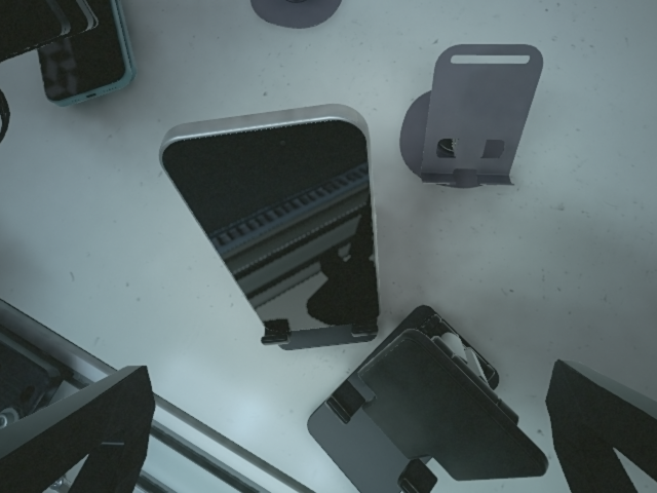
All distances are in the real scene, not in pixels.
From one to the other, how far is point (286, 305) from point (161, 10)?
0.310m

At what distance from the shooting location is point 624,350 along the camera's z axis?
0.247m

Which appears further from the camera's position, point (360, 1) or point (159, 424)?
point (360, 1)

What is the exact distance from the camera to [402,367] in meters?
0.161

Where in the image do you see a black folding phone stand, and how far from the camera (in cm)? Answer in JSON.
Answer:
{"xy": [434, 377], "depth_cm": 14.8}

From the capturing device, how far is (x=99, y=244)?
0.308 metres

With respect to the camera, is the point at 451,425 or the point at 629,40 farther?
the point at 629,40

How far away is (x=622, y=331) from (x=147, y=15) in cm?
45.6

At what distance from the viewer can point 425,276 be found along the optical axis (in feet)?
0.895

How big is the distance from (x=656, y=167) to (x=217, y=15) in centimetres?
37.4

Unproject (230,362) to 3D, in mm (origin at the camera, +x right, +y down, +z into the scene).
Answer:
(-68, 81, 275)

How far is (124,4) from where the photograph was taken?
361 mm

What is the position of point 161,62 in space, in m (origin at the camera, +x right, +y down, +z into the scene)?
(-0.144, -0.159, 0.342)

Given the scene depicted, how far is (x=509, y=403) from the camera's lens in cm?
24.8

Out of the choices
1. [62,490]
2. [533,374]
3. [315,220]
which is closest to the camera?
[315,220]

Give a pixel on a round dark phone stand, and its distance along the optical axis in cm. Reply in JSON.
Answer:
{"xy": [479, 125], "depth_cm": 23.3}

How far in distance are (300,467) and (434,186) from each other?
0.707 feet

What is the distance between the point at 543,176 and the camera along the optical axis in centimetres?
28.0

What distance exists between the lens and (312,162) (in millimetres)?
133
